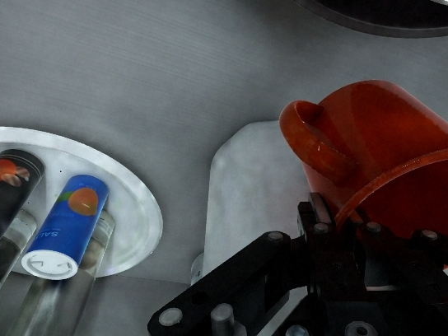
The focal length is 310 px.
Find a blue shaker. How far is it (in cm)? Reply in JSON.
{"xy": [69, 238], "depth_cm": 25.6}
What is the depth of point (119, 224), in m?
0.36
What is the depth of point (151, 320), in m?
0.08
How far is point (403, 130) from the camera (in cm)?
13.6
